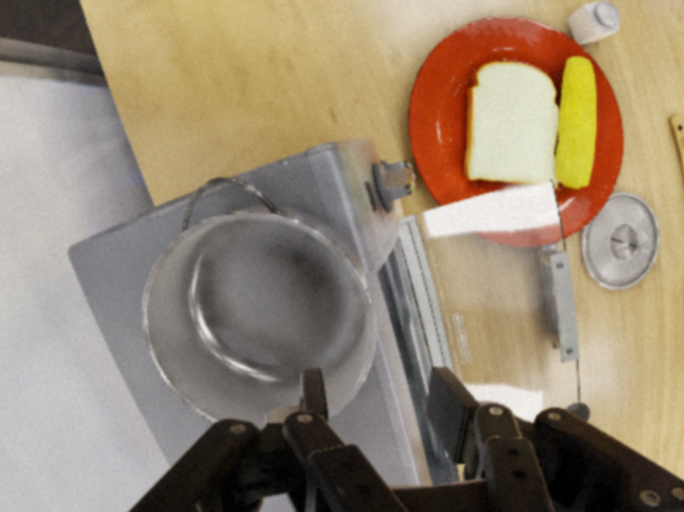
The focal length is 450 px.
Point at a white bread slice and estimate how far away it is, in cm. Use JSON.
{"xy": [497, 123], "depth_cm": 40.4}
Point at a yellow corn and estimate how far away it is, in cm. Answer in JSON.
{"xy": [573, 141], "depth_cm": 37.6}
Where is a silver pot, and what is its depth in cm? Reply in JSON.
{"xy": [272, 288], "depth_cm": 26.6}
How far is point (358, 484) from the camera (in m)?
0.086
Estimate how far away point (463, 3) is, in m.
0.380
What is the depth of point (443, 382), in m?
0.151
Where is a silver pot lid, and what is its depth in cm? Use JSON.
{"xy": [611, 234], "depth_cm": 43.2}
